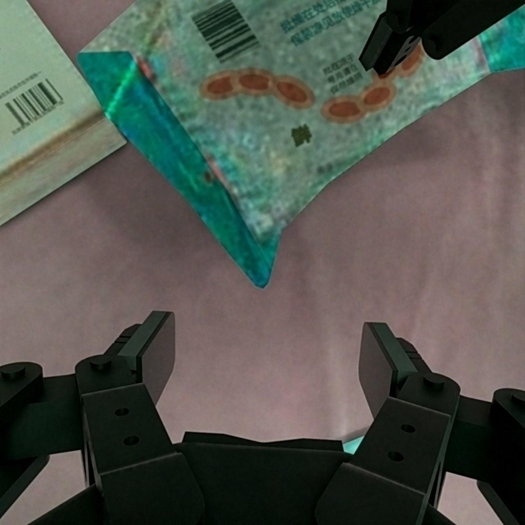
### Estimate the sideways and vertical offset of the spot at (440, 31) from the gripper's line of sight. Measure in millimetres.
right by 59, then up by 104

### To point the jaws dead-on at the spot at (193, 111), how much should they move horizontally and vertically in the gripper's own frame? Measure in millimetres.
left by 37, then up by 82

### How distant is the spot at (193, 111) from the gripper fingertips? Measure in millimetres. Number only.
122

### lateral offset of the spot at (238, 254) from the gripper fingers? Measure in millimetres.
left by 15

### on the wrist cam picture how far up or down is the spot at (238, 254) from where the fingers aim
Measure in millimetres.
up by 16

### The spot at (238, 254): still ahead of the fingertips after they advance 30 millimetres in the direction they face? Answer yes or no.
Yes

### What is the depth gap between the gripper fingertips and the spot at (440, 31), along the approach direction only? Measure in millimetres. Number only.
28

